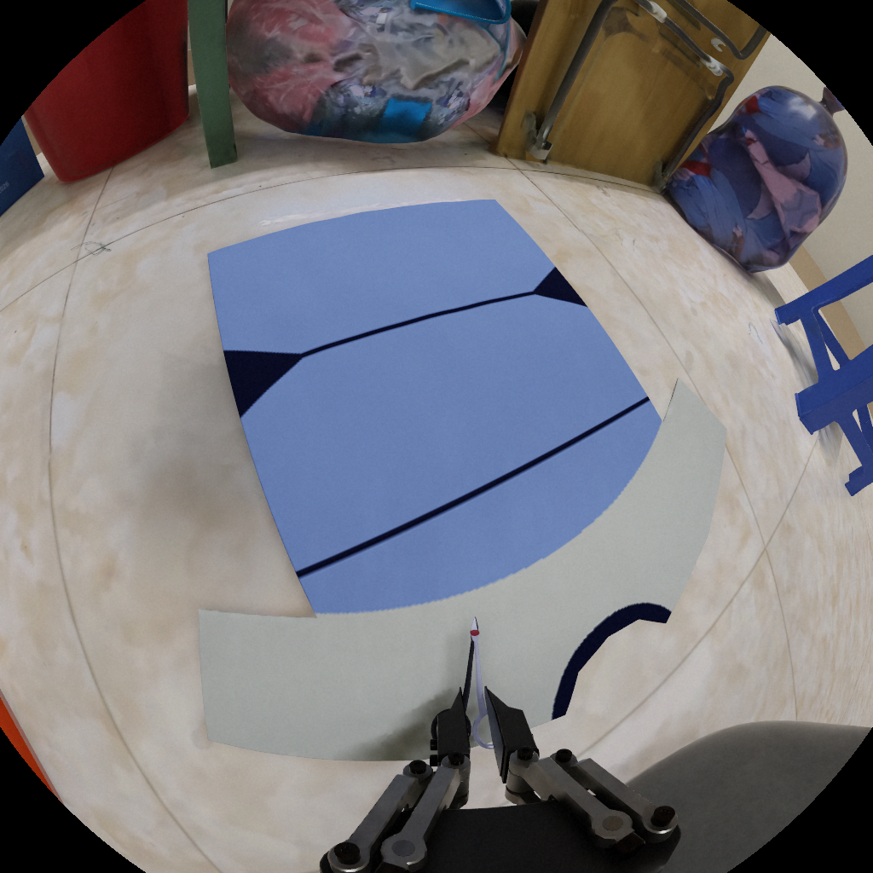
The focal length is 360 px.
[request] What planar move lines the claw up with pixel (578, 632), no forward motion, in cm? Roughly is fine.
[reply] Right 8 cm; up 0 cm
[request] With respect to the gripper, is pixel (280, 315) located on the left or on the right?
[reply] Left
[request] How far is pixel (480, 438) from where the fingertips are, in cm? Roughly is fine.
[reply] Approximately 16 cm
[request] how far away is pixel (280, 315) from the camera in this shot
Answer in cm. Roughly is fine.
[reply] Approximately 24 cm
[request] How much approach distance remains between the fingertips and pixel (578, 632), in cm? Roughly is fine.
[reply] Approximately 5 cm
